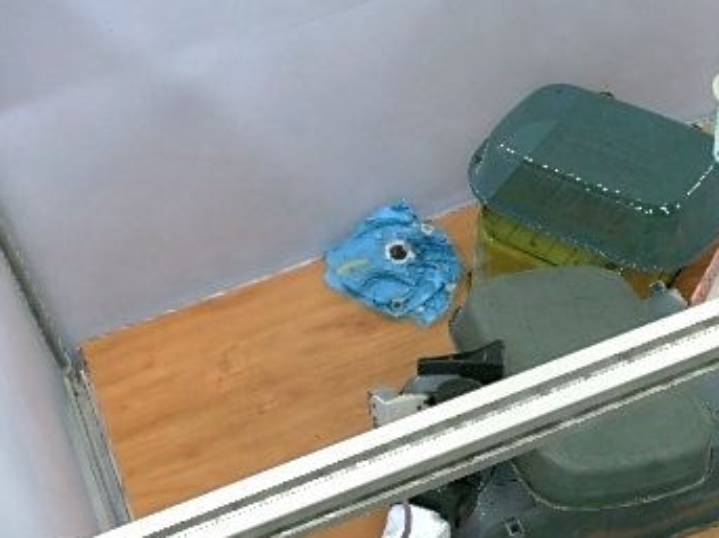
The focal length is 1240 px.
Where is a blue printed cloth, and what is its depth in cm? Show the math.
Pixel: (382, 248)
Opposite edges: (358, 301), (446, 236)
Size in pixels = √((446 - 358)² + (301 - 236)²) = 109 px
Real size ≈ 17.7 cm
Distance = focal length · real size / size in pixels = 1240 · 17.7 / 109 = 201.4 cm
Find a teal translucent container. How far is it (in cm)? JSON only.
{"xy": [600, 151], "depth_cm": 171.3}
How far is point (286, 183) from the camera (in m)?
1.90
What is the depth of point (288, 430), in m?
1.82
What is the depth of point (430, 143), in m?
1.94
